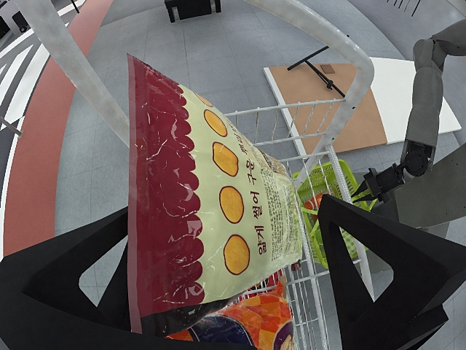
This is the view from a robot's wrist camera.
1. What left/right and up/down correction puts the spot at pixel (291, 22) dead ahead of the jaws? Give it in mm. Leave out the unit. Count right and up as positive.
[38, 97]
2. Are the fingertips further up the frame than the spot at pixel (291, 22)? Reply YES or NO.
NO
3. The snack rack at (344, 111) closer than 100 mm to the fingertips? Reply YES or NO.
NO
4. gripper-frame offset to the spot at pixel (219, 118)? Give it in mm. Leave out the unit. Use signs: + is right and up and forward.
[-10, 29, 58]
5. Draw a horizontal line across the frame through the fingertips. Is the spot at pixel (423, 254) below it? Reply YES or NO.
YES
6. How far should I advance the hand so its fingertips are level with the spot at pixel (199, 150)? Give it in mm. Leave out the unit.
19
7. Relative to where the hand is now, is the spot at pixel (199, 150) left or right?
left
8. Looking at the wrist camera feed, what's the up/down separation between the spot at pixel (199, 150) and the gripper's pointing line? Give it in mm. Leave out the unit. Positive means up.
23
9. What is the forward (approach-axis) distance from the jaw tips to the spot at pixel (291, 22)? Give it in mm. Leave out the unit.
68
